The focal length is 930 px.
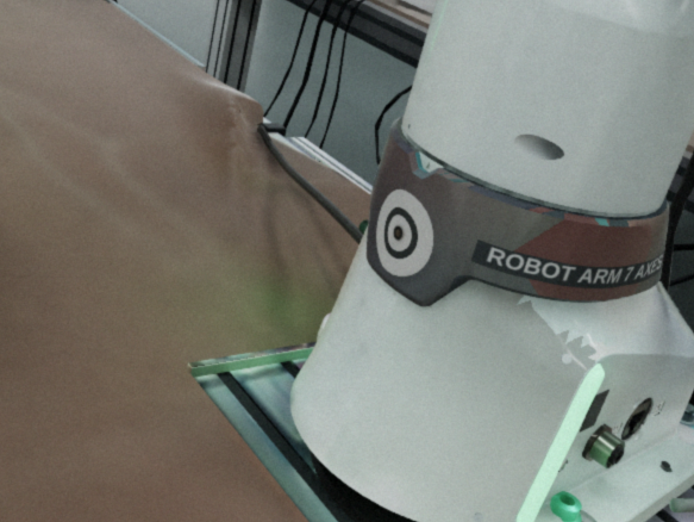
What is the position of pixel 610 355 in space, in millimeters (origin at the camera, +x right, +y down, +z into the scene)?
(102, 37, 365)

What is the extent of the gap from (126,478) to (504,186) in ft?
0.652

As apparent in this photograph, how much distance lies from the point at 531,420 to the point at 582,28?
0.150 m

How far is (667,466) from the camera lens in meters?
0.447

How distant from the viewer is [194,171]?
0.712 meters

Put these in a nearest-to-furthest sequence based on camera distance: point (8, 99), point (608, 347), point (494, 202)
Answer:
point (494, 202)
point (608, 347)
point (8, 99)

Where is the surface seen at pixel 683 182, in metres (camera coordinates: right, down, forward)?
(0.172, -0.040, 0.481)

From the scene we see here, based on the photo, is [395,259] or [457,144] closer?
[457,144]

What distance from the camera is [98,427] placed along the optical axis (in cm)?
41.5

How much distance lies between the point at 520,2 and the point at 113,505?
0.249 metres

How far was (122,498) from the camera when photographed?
37.8cm

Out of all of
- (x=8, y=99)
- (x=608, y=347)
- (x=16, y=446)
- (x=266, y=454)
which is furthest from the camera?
(x=8, y=99)

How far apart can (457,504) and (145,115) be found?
20.81 inches

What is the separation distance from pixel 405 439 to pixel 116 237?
0.280 m

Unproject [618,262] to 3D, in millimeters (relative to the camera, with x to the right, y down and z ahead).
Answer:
(102, 1, 353)

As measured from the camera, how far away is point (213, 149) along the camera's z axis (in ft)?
2.466

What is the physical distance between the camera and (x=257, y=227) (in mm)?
648

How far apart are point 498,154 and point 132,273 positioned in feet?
0.929

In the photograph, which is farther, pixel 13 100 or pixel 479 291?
pixel 13 100

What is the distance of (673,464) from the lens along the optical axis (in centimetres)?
45.4

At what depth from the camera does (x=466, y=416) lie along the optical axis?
1.214ft

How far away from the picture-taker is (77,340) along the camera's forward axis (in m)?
0.472

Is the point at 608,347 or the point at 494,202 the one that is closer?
the point at 494,202
